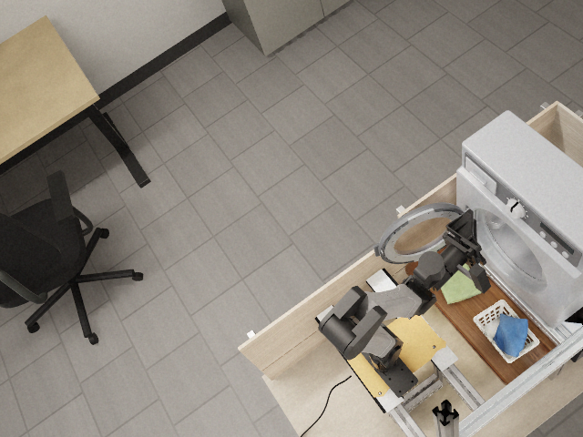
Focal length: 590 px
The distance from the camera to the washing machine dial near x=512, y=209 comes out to 1.31 metres.
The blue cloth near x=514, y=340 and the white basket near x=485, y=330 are 0.10 metres apart.
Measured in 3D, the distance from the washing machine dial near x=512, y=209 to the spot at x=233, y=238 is 1.87 metres.
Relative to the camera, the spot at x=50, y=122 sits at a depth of 2.67 metres.
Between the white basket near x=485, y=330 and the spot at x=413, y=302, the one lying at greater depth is the white basket near x=485, y=330.
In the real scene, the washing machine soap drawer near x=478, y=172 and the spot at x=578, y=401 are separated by 1.38 metres, point to point.
